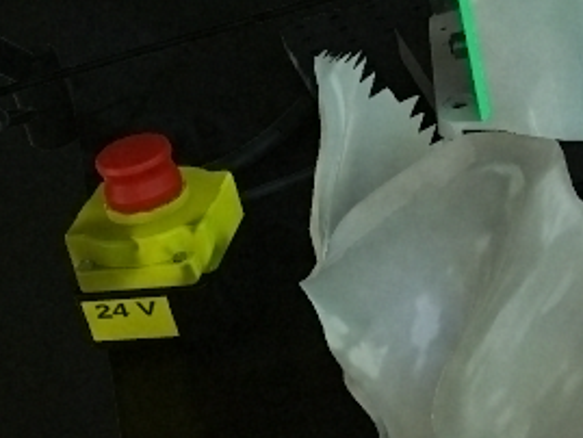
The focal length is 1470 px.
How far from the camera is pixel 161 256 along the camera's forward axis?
693 millimetres

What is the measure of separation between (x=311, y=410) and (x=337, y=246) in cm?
31.3

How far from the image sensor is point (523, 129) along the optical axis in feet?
2.306

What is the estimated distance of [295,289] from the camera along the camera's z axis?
73.3 cm

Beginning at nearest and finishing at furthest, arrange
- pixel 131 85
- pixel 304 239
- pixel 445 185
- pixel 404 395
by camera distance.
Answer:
pixel 445 185 < pixel 404 395 < pixel 304 239 < pixel 131 85

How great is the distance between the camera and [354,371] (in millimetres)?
376

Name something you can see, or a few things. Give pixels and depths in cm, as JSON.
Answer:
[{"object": "white plastic bag", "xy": [503, 419], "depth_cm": 29.5}, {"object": "stop switch", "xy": [135, 228], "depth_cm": 70.0}]

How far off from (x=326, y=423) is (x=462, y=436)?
0.333m

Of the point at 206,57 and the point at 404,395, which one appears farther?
the point at 206,57

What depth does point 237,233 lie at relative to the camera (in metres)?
0.734

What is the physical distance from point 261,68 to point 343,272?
64.2 centimetres

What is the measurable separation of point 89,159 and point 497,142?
626mm

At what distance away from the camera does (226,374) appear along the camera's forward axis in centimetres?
68.3

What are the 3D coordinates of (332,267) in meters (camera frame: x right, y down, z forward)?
(0.010, 0.012, 0.352)

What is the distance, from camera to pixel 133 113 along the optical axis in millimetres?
968

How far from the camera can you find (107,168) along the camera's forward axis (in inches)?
27.43

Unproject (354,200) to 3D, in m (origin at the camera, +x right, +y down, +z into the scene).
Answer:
(0.015, -0.005, 0.362)

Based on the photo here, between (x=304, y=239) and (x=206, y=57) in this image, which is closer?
(x=304, y=239)
